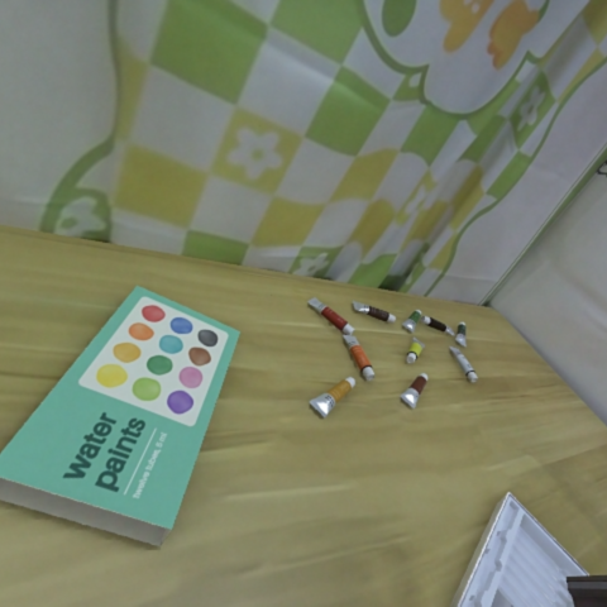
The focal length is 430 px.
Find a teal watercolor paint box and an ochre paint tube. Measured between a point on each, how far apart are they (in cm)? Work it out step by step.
Teal watercolor paint box: pixel (71, 463), depth ≈ 22.9 cm
Ochre paint tube: pixel (323, 405), depth ≈ 38.9 cm
Offset in the image plane ≈ 12.6 cm
Depth offset = 38.9 − 22.9 = 16.0 cm
Total distance = √(offset in the image plane² + depth offset²) = √(12.6² + 16.0²) = 20.4 cm
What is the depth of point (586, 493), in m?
0.533
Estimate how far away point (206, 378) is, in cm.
32.2
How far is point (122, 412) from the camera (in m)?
0.266
